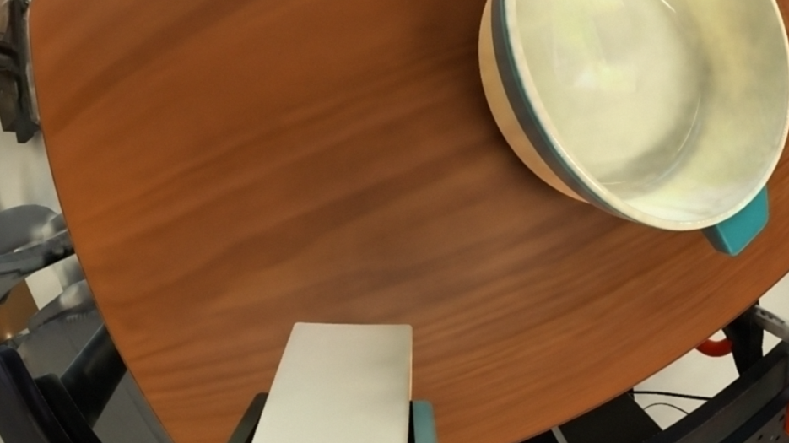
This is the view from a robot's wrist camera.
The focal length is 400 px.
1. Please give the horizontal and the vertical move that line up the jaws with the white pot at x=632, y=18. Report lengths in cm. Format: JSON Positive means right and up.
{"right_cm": 12, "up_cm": 13}
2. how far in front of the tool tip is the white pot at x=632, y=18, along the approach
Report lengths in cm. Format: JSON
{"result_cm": 7}
